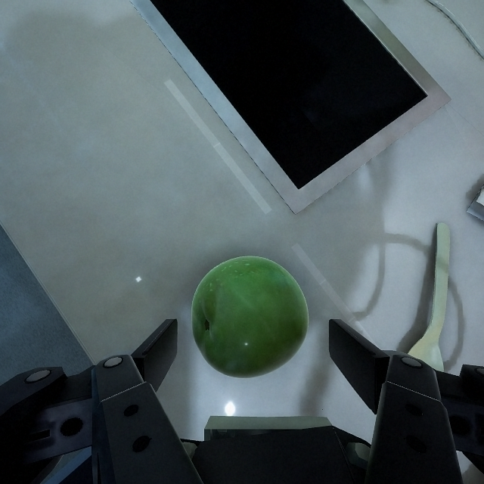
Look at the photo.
The real-world width of the green apple at [246, 330] is close to 6.6 cm.
Of the pale spoon at [429, 342] and the green apple at [246, 330], the camera is closer to the green apple.
